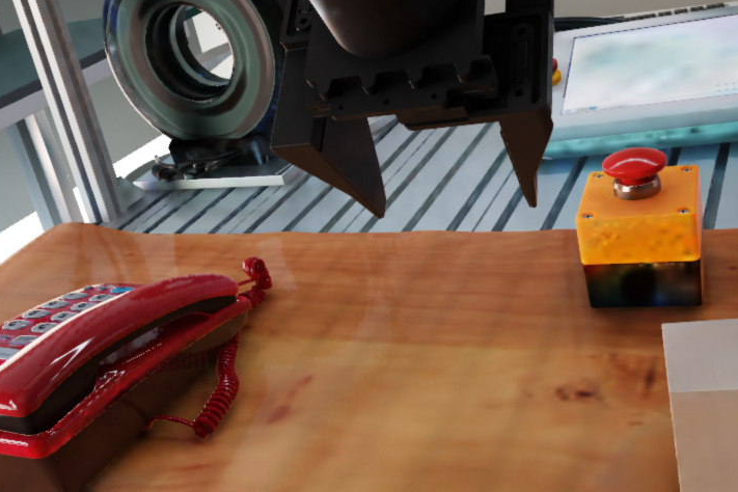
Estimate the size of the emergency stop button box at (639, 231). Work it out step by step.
Actual size ≈ 10.1 cm
Edges: (638, 147), (641, 307)
Size in pixels = √((641 - 638)² + (307 - 147)²) = 160 px
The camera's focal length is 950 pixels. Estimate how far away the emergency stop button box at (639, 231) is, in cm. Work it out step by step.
Depth = focal length · actual size / size in pixels = 950 · 10.1 / 160 = 60.0 cm
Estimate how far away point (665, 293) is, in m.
0.594
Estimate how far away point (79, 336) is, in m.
0.553
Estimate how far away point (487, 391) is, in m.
0.558
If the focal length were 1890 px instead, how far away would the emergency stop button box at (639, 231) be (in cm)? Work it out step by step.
Depth = focal length · actual size / size in pixels = 1890 · 10.1 / 160 = 119.3 cm
